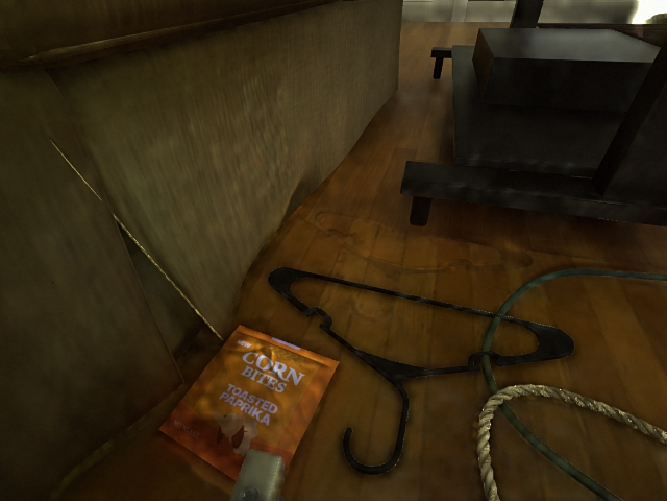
Can you tell how far the rope @ (487, 471) is from the camera, in cm? Round it.
Answer:
30 centimetres.
Can you tell how far the orange snack packet @ (278, 399) is from the camera, in cm? Round it.
Answer:
34 centimetres.
Can you tell how far the surface at (642, 342) is from the camera, in cm? Round it.
Answer:
42 centimetres.
Can you tell how far the hanger @ (559, 349) is from the camera, in cm? Round it.
Answer:
41 centimetres.
